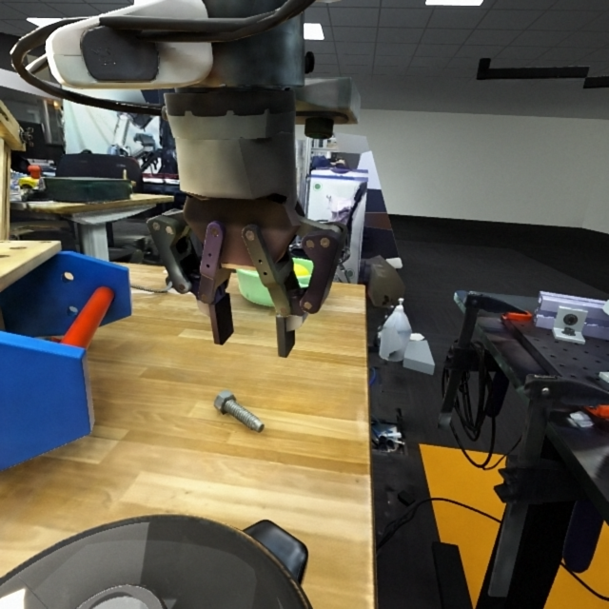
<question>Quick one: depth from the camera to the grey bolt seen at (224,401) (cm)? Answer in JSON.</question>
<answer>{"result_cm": 33.9}</answer>
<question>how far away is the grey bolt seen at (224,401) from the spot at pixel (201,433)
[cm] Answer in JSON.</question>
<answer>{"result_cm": 3.3}</answer>
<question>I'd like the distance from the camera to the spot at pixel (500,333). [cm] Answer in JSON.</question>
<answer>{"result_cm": 57.0}</answer>
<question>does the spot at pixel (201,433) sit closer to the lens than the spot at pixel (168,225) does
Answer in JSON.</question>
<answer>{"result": false}</answer>
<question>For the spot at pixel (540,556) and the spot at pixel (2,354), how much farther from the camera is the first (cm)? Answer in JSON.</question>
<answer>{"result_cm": 30.9}</answer>
